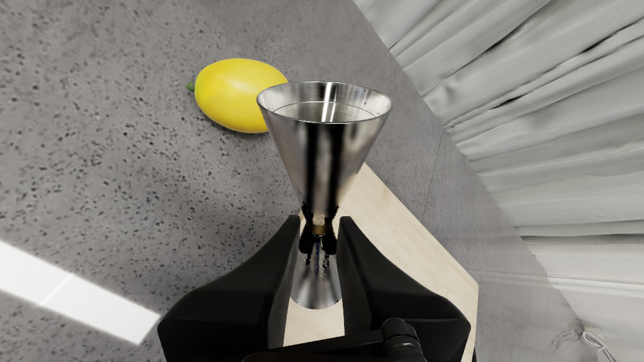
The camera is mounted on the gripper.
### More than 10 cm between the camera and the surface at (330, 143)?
No

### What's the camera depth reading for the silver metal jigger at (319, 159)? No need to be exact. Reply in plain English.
The distance from the camera to the silver metal jigger at (319, 159) comes out to 7 cm.

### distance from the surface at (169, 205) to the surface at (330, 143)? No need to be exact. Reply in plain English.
The estimated distance from the surface at (330, 143) to the surface at (169, 205) is 17 cm.

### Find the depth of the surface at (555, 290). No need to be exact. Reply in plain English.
The image puts the surface at (555, 290) at a depth of 76 cm.

